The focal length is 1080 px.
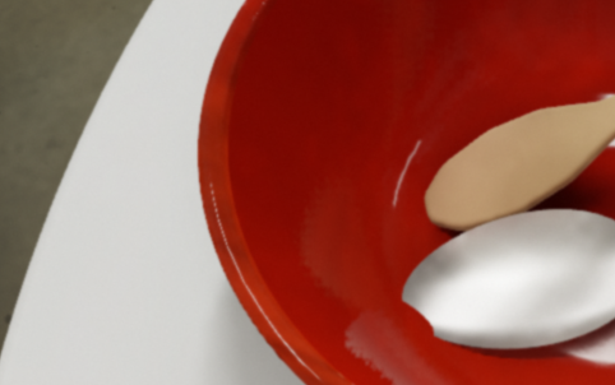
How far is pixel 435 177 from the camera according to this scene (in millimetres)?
255

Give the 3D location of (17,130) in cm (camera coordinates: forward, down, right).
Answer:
(123.1, -7.0, -33.0)

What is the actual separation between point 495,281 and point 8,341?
113mm

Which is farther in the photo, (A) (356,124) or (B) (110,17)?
(B) (110,17)

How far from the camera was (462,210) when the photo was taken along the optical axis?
0.25 m

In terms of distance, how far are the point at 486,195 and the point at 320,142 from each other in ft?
0.13

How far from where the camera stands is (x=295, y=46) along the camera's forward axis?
23.5 cm

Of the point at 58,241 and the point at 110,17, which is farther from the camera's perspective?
the point at 110,17

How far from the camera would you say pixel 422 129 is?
26.1 cm

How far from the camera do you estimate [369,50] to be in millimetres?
252

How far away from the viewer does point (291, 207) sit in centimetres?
22.5

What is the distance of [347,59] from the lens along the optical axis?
0.25 metres

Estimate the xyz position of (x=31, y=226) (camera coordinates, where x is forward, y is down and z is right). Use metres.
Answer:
(1.149, 0.036, -0.294)

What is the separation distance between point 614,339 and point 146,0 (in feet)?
3.82

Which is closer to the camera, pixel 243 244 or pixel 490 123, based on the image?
pixel 243 244

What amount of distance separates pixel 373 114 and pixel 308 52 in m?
0.03

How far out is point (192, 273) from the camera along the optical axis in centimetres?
25.7

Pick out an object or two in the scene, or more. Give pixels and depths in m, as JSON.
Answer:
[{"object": "small wooden spoon", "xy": [489, 186], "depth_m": 0.247}]
